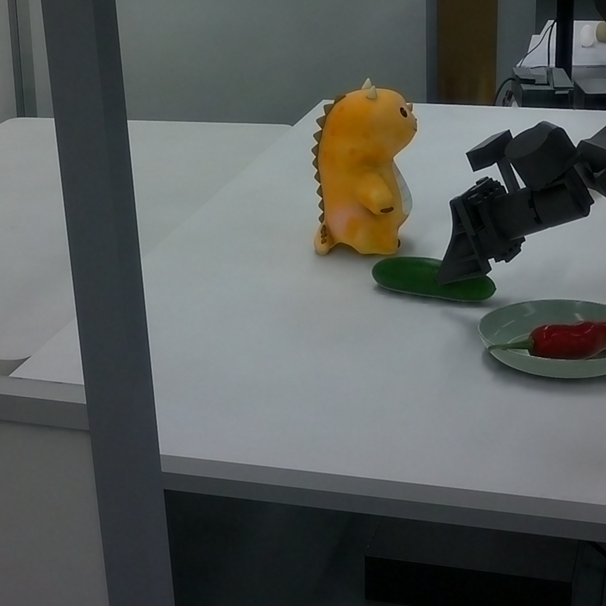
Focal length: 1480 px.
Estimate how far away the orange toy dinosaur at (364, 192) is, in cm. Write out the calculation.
Physical size ≈ 24.0 cm
Edges: (364, 83), (364, 253)
Size in pixels = 253 − 83 = 170 px
Depth = focal length × physical size ÷ size in pixels = 1480 × 24.0 ÷ 170 = 208.9 cm
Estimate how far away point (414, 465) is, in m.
1.465
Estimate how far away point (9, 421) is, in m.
0.914
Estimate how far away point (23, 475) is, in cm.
92.4
